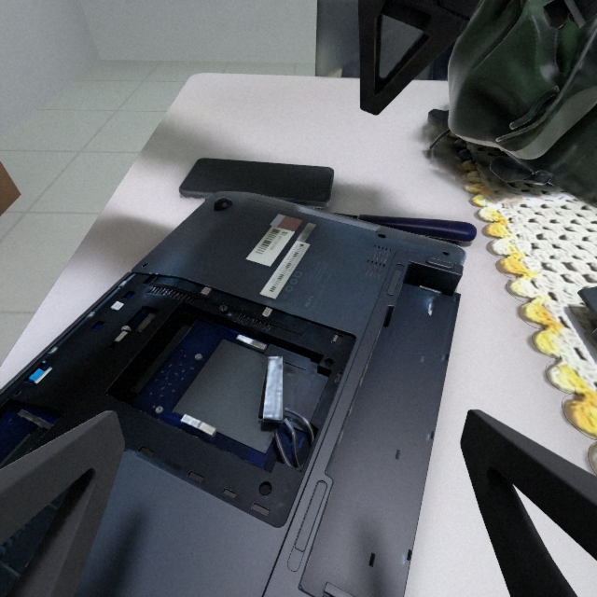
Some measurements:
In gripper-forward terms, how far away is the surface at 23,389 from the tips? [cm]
9.3 centimeters.
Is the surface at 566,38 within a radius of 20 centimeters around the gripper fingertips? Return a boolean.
False
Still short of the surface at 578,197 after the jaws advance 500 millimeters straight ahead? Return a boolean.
False
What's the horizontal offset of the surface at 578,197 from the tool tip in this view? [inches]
11.9 inches right.
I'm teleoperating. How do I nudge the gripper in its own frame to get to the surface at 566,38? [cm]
22.3 centimeters right; 14.2 centimeters up; 28.4 centimeters forward.
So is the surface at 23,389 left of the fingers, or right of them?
Left.
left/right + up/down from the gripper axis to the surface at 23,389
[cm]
16.1 centimeters left; 6.3 centimeters down.
